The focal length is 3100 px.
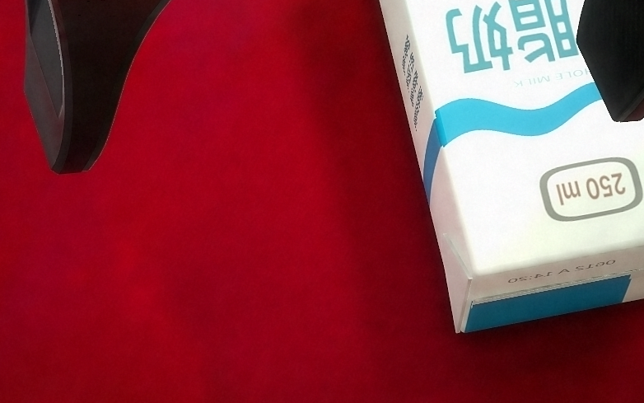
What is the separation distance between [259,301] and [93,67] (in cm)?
28.7

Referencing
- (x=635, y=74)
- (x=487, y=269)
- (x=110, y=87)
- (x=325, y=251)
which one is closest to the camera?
(x=110, y=87)

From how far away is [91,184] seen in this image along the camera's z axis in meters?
0.779

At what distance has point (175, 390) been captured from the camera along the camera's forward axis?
0.758 metres

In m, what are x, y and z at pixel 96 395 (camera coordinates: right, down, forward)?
(-0.055, 0.047, 0.757)

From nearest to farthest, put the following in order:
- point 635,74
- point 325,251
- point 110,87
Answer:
point 110,87 → point 635,74 → point 325,251

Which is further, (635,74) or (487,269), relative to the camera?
(487,269)

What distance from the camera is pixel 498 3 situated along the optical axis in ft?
2.468

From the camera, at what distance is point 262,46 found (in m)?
0.795

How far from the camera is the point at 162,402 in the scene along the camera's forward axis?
756 mm

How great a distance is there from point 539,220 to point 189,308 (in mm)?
94

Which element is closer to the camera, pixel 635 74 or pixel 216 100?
pixel 635 74

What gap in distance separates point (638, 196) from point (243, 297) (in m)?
0.103

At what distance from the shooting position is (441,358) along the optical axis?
761 millimetres

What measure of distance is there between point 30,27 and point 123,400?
0.836ft

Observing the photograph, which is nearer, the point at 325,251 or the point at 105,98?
the point at 105,98

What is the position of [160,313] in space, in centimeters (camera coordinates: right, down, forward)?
(-4.0, 2.8, 76.5)

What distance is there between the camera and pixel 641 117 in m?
0.555

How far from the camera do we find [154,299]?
767 mm

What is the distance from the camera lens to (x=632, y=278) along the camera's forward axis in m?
0.749

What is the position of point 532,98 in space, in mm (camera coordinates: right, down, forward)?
(50, -25, 742)

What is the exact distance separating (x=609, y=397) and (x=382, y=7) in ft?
0.384

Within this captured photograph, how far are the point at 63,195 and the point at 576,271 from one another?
13.3 centimetres
